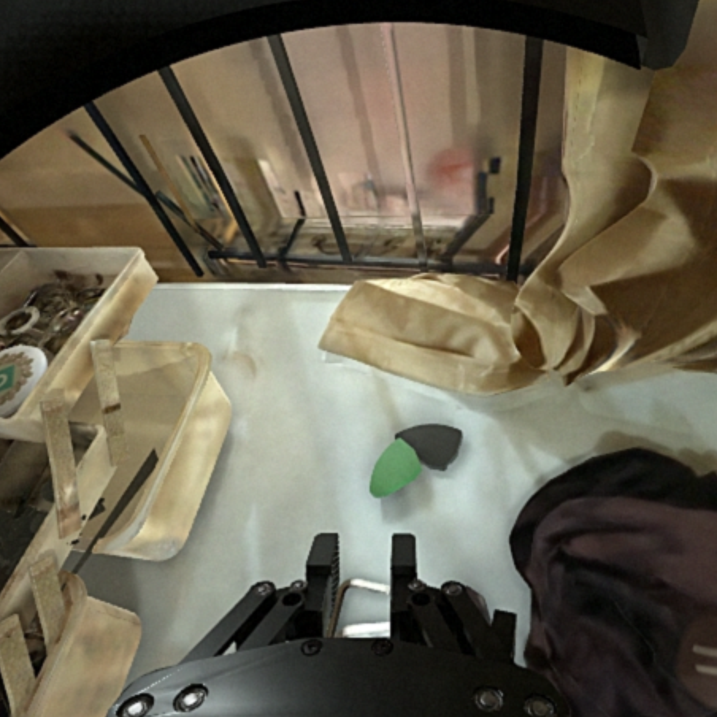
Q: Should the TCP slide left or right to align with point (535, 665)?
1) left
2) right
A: 2) right
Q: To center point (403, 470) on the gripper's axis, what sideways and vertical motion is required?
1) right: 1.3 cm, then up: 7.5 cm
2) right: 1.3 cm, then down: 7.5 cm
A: 2) right: 1.3 cm, then down: 7.5 cm
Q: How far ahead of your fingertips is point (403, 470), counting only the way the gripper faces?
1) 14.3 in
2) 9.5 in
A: 2) 9.5 in
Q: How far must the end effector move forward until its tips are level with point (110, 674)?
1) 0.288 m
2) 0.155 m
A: 2) 0.155 m
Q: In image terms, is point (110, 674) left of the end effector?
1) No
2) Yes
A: 2) Yes
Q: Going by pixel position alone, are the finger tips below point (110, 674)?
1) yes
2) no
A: 2) no
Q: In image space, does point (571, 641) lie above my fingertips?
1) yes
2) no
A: 2) no
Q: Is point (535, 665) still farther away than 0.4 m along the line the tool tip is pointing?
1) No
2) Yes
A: 1) No
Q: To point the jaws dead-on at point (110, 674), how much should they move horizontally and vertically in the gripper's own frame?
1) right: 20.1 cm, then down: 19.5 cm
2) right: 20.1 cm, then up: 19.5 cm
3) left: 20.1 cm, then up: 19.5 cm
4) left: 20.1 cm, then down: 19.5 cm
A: 4) left: 20.1 cm, then down: 19.5 cm
